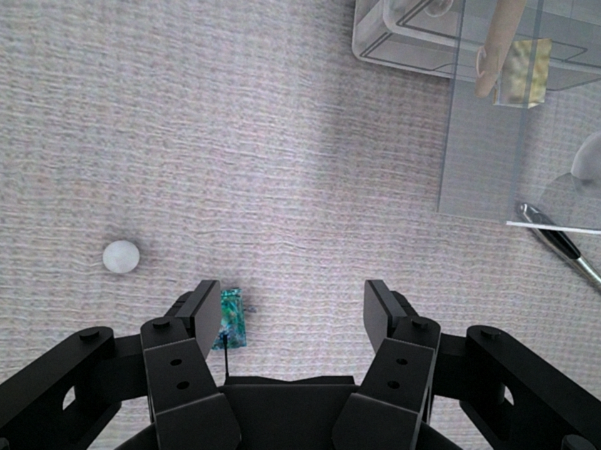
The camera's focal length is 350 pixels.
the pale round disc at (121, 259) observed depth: 25.5 cm
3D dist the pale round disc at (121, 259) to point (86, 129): 10.1 cm
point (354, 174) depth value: 31.3 cm
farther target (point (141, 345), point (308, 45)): point (308, 45)
